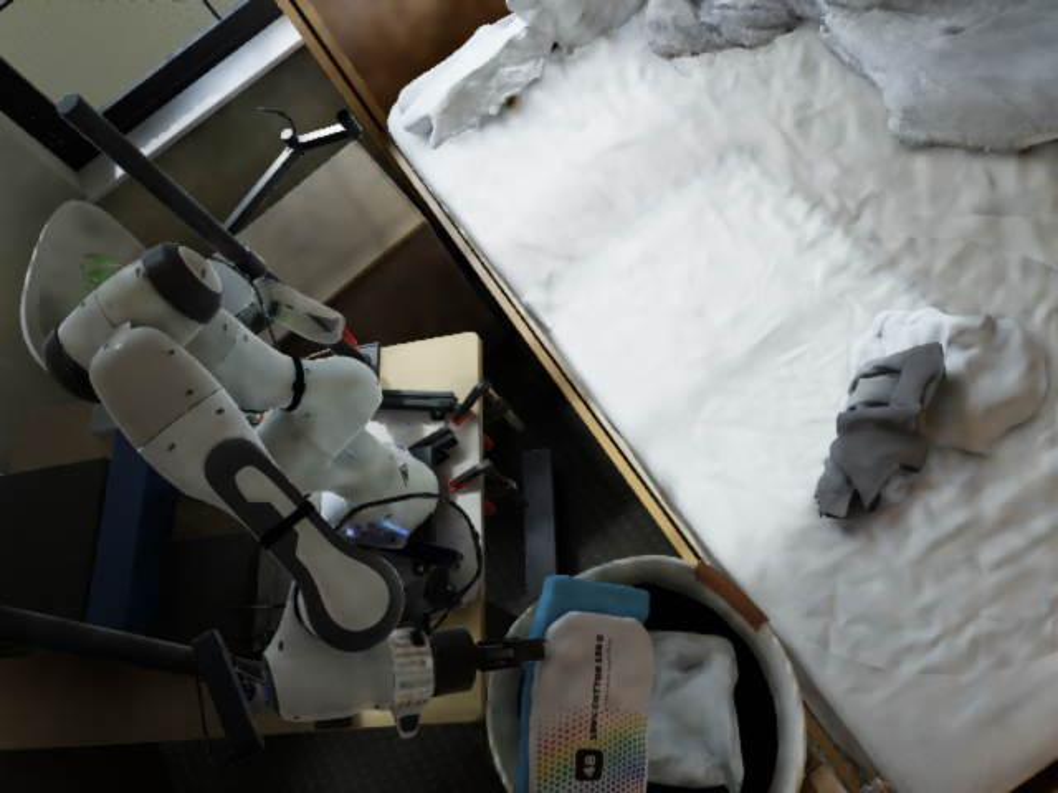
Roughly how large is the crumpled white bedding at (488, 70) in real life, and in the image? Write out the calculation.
Actual size ≈ 37.5 cm
Edges: (409, 132), (540, 30)
Apparent size = √((540 - 409)² + (132 - 30)²) = 166 px
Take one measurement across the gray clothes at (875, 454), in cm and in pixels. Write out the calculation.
Actual size ≈ 29.7 cm
Edges: (855, 517), (910, 348)
Apparent size = √((910 - 855)² + (517 - 348)²) = 178 px
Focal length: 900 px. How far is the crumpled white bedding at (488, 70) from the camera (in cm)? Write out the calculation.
Distance = focal length · actual size / apparent size = 900 · 37.5 / 166 = 203.3 cm
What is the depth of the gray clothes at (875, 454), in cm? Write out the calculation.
Distance = focal length · actual size / apparent size = 900 · 29.7 / 178 = 150.2 cm
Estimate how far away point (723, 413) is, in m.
1.66
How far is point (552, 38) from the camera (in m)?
2.07
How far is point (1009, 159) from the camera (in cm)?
167.3
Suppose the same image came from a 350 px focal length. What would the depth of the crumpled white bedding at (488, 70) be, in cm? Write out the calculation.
Distance = focal length · actual size / apparent size = 350 · 37.5 / 166 = 79.1 cm
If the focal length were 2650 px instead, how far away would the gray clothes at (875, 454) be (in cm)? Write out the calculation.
Distance = focal length · actual size / apparent size = 2650 · 29.7 / 178 = 442.2 cm
